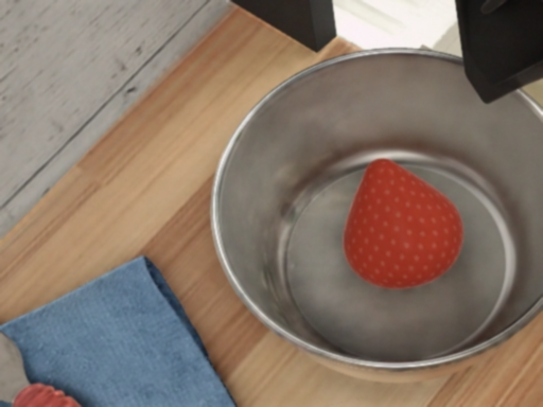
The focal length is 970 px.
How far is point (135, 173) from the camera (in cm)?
38.9
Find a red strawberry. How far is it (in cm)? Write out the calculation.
Pixel: (401, 237)
Endpoints: (350, 206), (456, 259)
Size in the image = sqrt((456 - 350)**2 + (259 - 206)**2) = 119 px
Real size ~ 4.0 cm
Depth = focal length * real size / size in the image = 970 * 4.0 / 119 = 32.6 cm
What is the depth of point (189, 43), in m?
0.418
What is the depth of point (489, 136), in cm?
35.1
